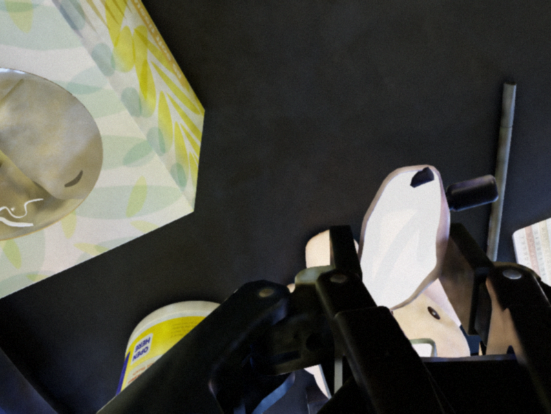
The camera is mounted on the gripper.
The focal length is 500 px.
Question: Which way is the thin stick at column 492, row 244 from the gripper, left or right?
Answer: Right, that's it.

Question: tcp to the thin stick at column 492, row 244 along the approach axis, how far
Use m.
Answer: The thin stick at column 492, row 244: 0.210 m.

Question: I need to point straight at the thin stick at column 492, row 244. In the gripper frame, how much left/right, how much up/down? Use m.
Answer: Move 0.121 m right and 0.095 m down.

